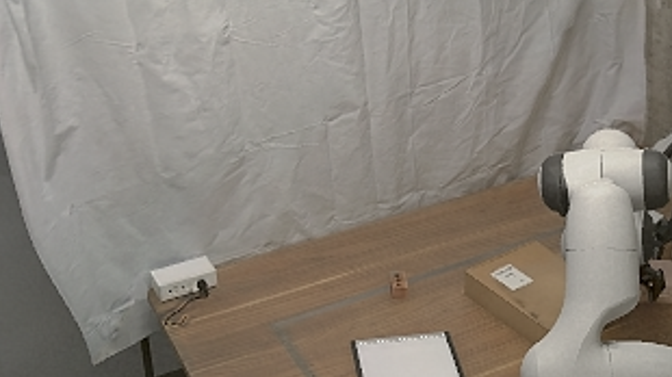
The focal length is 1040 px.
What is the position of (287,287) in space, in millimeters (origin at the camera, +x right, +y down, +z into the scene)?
(-114, 229, 2431)

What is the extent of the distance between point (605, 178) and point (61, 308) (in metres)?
2.041

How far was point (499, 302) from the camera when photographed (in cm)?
227.8

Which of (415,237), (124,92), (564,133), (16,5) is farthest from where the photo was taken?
(564,133)

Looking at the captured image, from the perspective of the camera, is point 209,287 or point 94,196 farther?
point 209,287

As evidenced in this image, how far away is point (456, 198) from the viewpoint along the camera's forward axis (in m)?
2.753

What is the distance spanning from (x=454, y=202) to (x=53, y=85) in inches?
44.41

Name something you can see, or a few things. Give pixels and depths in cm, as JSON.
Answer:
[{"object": "white power socket box", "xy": [181, 274], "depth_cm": 240.7}]

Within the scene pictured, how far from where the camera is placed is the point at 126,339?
2457 millimetres

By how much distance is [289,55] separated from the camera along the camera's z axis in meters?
2.316

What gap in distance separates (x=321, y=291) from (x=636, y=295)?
3.105ft

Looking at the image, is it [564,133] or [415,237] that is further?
[564,133]

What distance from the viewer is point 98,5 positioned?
204.3cm

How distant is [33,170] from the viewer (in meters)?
2.121

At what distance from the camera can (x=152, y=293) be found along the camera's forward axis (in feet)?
7.953

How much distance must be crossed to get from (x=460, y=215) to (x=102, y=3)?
1101 millimetres

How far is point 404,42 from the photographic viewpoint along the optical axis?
2451mm

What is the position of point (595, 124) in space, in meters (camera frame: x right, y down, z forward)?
(0.720, -0.178, 2.887)
